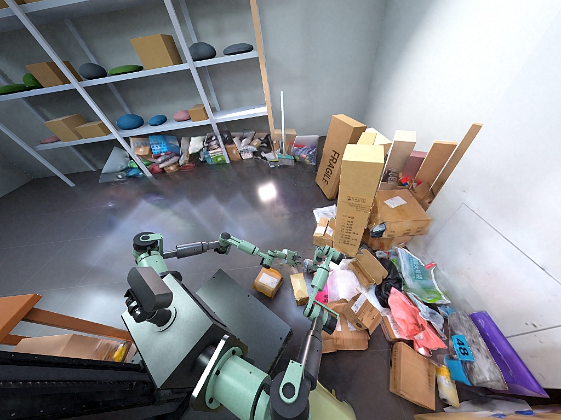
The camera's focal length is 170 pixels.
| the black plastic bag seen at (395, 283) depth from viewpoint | 101.9 centimetres. |
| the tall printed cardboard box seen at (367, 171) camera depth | 82.6 centimetres. |
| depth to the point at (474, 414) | 69.4 centimetres. |
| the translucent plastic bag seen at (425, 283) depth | 100.5 centimetres. |
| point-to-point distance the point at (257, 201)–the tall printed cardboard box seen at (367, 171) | 138.6 centimetres. |
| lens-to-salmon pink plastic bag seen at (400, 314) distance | 91.5 centimetres. |
